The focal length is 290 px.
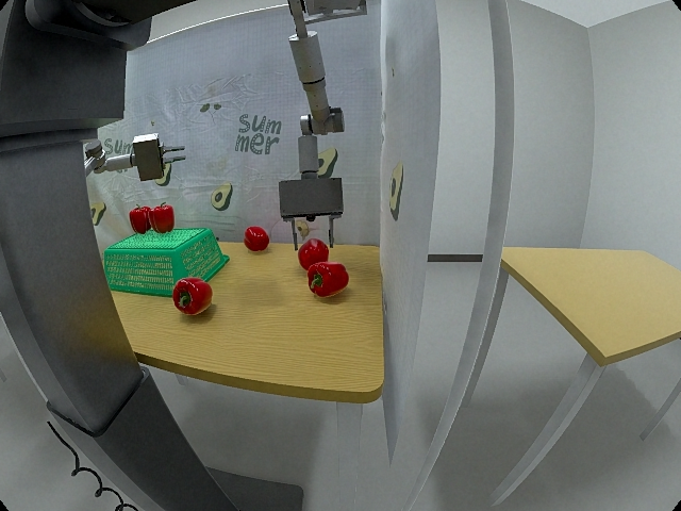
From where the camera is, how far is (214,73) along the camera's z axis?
0.770 m

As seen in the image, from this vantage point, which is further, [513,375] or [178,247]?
[513,375]

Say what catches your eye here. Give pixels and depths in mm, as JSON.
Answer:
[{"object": "green plastic basket", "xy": [175, 249], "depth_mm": 586}, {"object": "red pepper", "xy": [329, 275], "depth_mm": 561}]

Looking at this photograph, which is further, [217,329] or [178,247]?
[178,247]

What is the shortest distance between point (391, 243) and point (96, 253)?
17.85 inches

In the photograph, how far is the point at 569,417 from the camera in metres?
0.441

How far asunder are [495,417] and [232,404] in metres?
1.187

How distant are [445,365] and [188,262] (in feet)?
4.301

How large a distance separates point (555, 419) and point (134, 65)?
1.737 metres

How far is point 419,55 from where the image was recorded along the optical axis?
0.258 metres

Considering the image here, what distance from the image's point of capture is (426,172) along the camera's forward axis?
0.880ft

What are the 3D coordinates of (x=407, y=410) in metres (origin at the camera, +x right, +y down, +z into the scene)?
(0.292, 0.679, 1.120)

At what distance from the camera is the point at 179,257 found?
23.13 inches

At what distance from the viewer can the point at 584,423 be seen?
0.835 meters

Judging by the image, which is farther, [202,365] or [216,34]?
[216,34]

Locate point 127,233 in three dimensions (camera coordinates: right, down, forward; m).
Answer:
(-0.848, -0.087, 0.928)

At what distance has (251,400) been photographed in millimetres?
1169

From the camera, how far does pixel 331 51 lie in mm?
724
